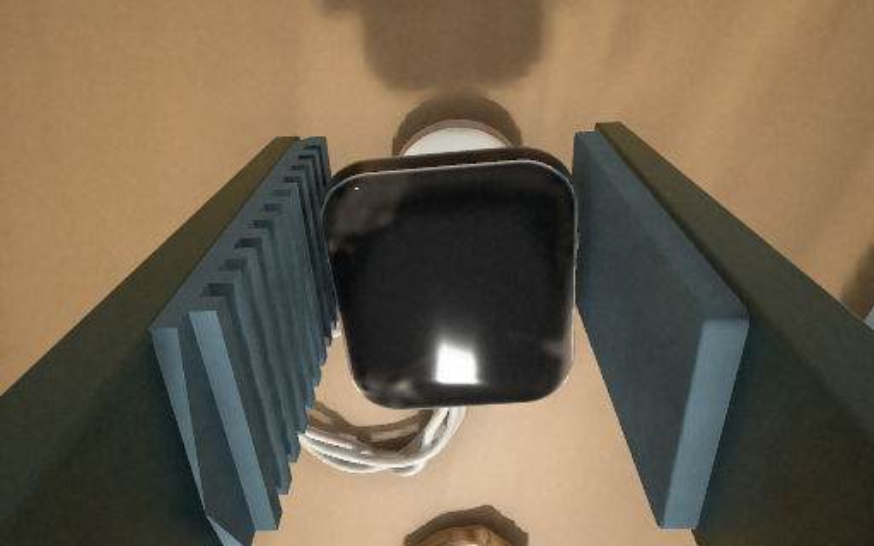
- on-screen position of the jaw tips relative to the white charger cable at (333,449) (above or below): above
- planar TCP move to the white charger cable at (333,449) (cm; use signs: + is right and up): -3, -9
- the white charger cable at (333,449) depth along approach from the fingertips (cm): 4
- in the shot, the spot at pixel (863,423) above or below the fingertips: below
